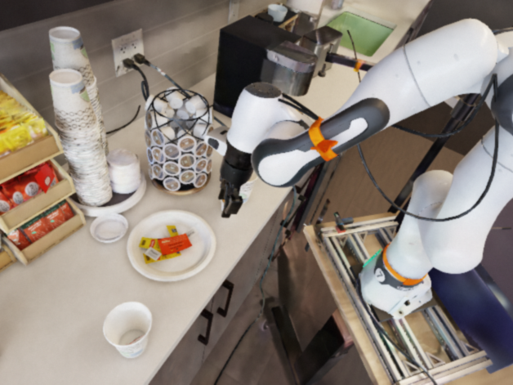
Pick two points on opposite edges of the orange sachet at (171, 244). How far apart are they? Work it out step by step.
True size ≈ 8.0 cm
Edge pixels: (160, 247), (190, 241)
Size in pixels = sqrt((190 - 160)^2 + (247 - 241)^2) = 31 px
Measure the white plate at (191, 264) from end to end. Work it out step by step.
True size ≈ 22.7 cm
Edge pixels: (126, 245), (215, 245)
Size in pixels = 215 - 126 = 89 px
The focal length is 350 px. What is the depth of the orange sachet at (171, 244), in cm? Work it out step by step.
Depth = focal length * true size / size in pixels = 350 * 8.0 / 31 = 90.3 cm
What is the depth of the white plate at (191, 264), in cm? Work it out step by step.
Depth = focal length * true size / size in pixels = 350 * 22.7 / 89 = 89.3 cm
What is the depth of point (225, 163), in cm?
76.9
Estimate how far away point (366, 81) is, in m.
0.561
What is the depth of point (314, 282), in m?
1.936
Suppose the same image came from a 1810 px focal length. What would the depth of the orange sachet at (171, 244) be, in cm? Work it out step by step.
Depth = focal length * true size / size in pixels = 1810 * 8.0 / 31 = 467.1 cm
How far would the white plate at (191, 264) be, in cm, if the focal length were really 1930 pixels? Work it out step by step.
Depth = focal length * true size / size in pixels = 1930 * 22.7 / 89 = 492.3 cm
